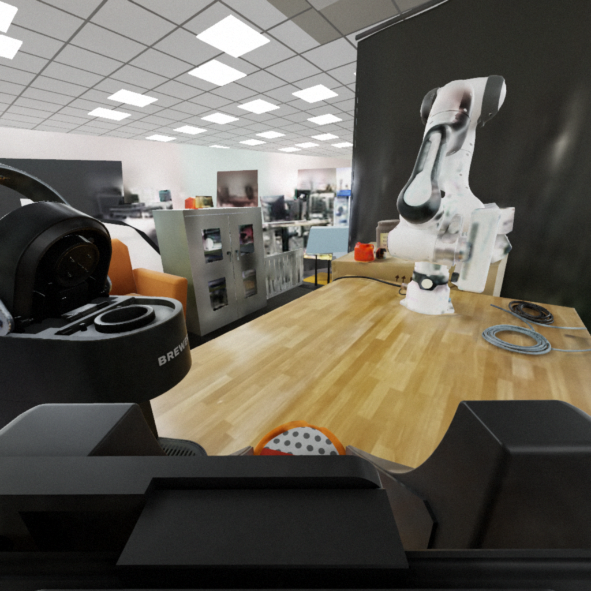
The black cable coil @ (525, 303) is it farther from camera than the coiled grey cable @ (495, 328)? Yes.
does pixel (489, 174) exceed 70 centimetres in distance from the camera Yes.
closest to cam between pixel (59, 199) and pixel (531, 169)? Out of pixel (59, 199) and pixel (531, 169), closest to the camera is pixel (59, 199).
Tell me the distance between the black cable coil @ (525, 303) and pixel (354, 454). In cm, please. A string stretched from the black cable coil @ (525, 303) to pixel (354, 454) would measure 119.1 centimetres.
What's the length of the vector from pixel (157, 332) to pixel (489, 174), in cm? Between pixel (157, 332) and pixel (489, 174), the distance is 190.2 centimetres.
